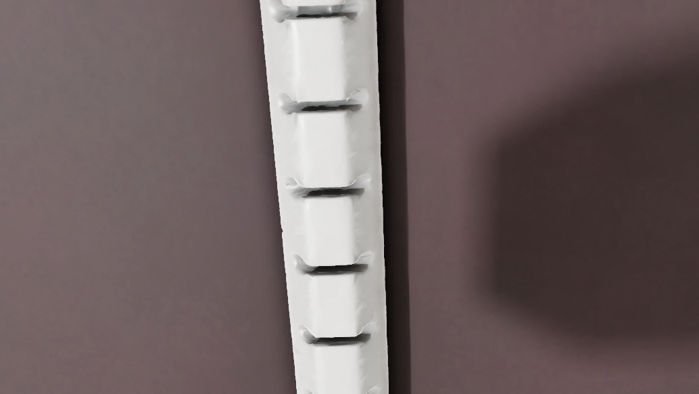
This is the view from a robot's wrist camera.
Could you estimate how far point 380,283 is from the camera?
approx. 0.15 metres

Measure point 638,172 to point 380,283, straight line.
approx. 0.05 metres

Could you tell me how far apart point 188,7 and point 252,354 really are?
approx. 0.07 metres

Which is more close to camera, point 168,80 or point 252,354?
point 168,80

